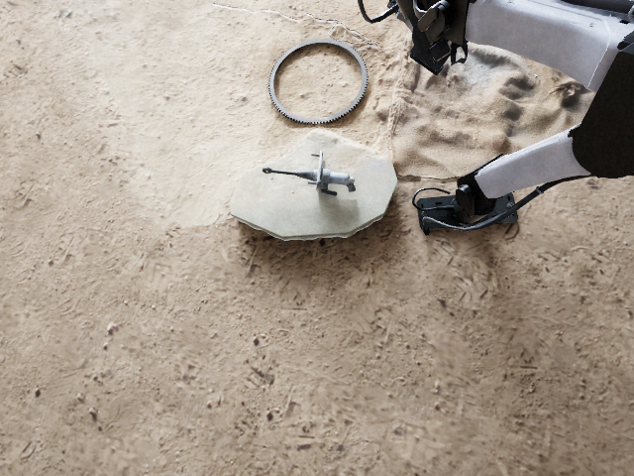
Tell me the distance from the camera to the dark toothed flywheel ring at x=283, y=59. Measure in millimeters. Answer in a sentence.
The camera sees the dark toothed flywheel ring at x=283, y=59 at a depth of 829mm.
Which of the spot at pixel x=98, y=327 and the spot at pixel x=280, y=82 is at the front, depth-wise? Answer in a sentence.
Between the spot at pixel x=98, y=327 and the spot at pixel x=280, y=82, the lens is nearest to the spot at pixel x=98, y=327.
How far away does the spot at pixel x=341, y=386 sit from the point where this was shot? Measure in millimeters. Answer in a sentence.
Measured from the camera, the spot at pixel x=341, y=386 is 646mm away.
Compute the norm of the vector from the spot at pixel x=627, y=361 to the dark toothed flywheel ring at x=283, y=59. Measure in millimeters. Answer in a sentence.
The distance of the spot at pixel x=627, y=361 from the dark toothed flywheel ring at x=283, y=59 is about 990mm.
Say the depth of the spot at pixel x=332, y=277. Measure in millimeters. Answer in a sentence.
From where the picture was taken, the spot at pixel x=332, y=277 is about 682mm away.
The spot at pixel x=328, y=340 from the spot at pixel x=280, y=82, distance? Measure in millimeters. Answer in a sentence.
distance from the spot at pixel x=328, y=340 to the spot at pixel x=280, y=82 is roughly 642mm
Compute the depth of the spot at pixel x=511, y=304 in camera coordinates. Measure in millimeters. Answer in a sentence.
The spot at pixel x=511, y=304 lies at roughly 667mm from the camera.
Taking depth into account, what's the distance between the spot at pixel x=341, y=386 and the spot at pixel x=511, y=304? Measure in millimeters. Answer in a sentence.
Measured point to point, the spot at pixel x=341, y=386 and the spot at pixel x=511, y=304 are 381mm apart.
